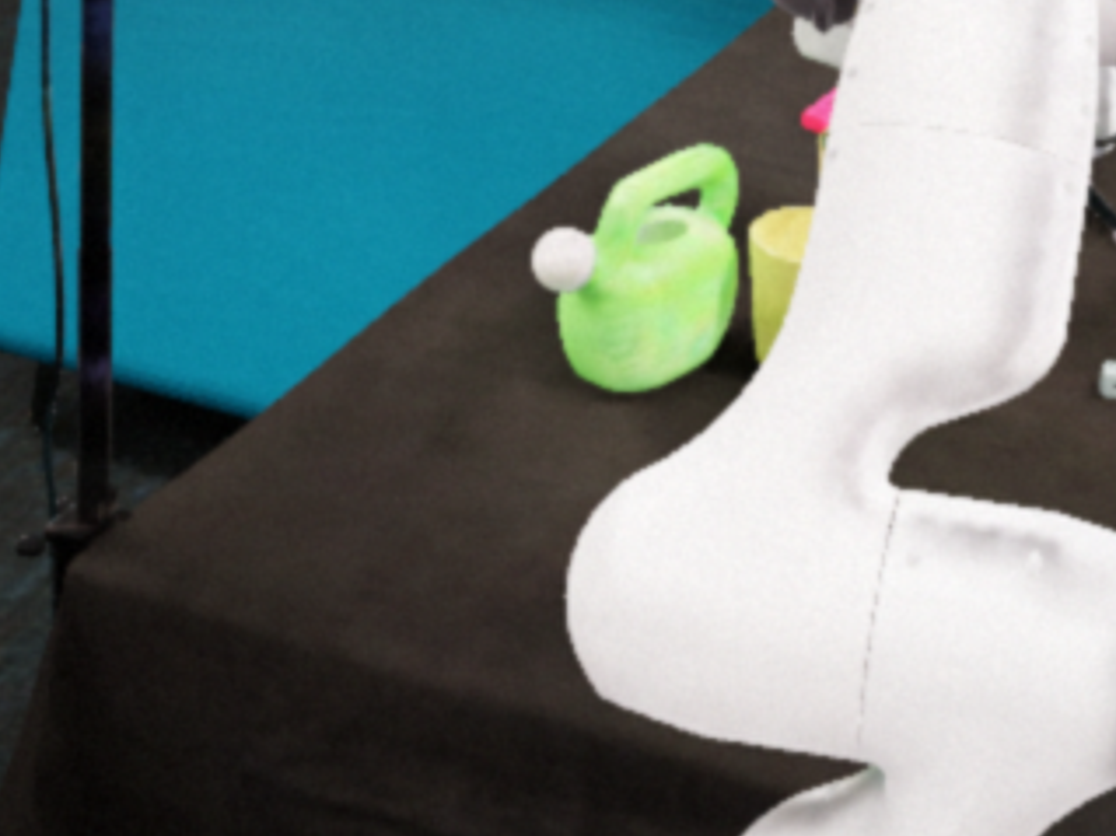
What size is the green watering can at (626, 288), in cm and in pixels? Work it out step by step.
Actual size ~ 10.8 cm
Edge pixels: (560, 319), (731, 240)
Size in the image = sqrt((731 - 560)**2 + (319 - 240)**2) = 188 px
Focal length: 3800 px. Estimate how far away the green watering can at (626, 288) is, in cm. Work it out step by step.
Depth = focal length * actual size / size in the image = 3800 * 10.8 / 188 = 218.3 cm
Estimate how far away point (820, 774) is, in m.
1.796
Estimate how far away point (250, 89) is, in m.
2.990
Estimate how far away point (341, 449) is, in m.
2.039
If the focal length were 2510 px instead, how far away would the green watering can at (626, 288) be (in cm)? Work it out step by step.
Depth = focal length * actual size / size in the image = 2510 * 10.8 / 188 = 144.2 cm
